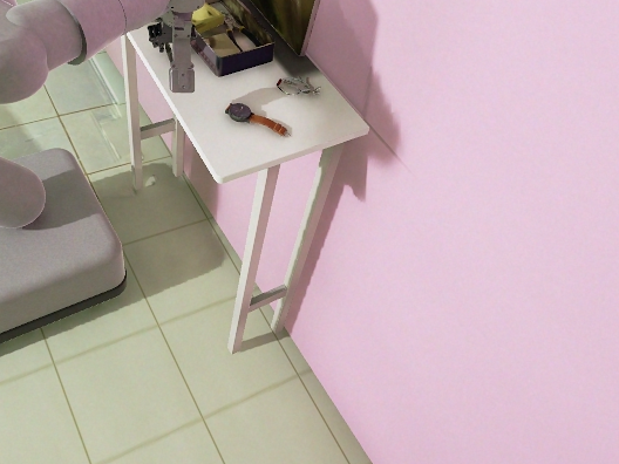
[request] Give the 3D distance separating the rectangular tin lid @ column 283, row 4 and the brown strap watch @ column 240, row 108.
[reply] 0.29 m
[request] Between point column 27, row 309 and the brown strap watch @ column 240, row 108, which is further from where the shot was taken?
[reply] point column 27, row 309
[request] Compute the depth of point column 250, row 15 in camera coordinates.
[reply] 1.24 m
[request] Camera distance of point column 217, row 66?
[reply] 1.15 m
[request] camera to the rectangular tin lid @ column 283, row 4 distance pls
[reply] 1.24 m
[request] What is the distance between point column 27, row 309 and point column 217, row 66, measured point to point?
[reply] 0.93 m
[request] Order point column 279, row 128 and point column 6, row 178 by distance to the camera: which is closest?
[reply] point column 279, row 128
